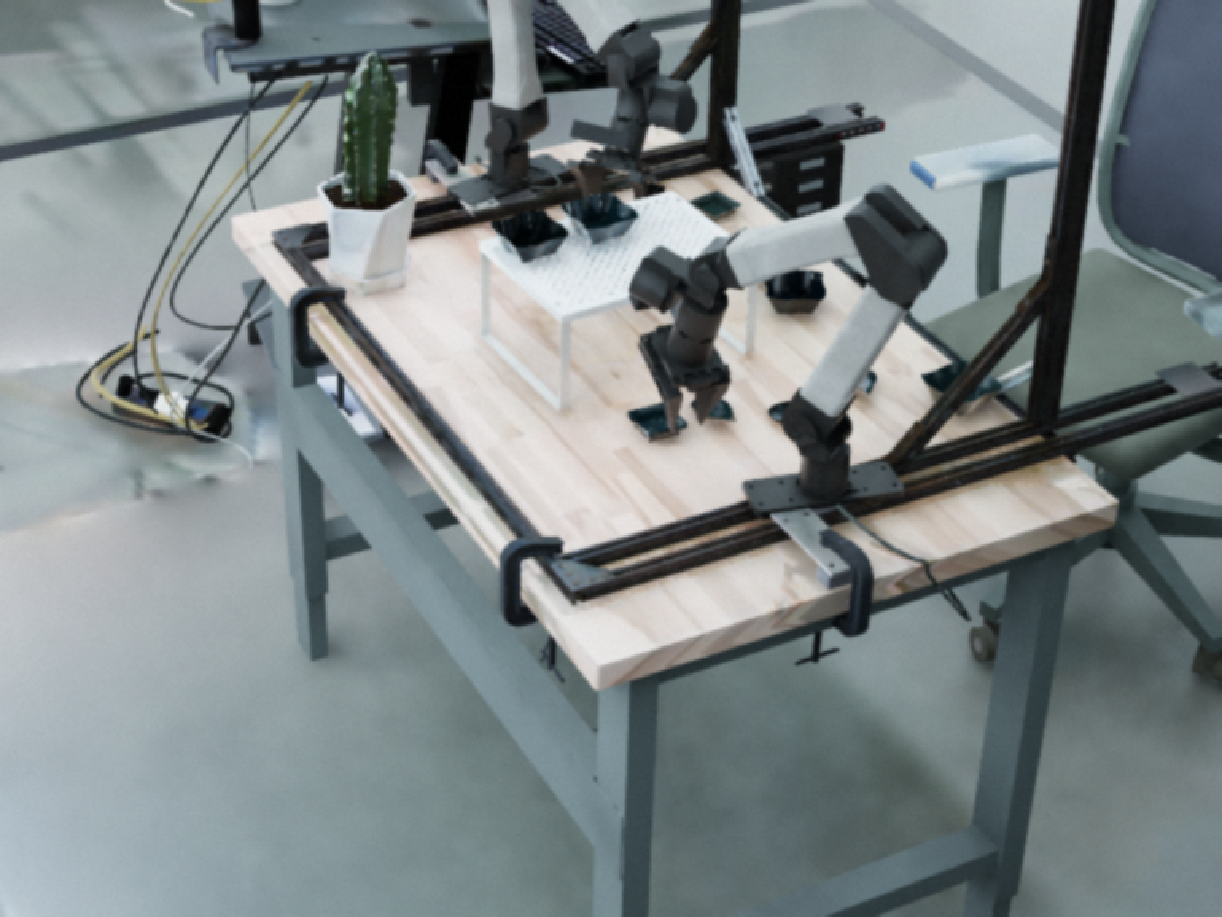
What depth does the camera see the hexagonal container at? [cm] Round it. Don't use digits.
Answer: Three hundred forty-seven centimetres.
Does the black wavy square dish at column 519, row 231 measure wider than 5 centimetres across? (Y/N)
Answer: Y.
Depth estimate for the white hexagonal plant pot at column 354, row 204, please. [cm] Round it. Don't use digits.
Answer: Three hundred forty-one centimetres.
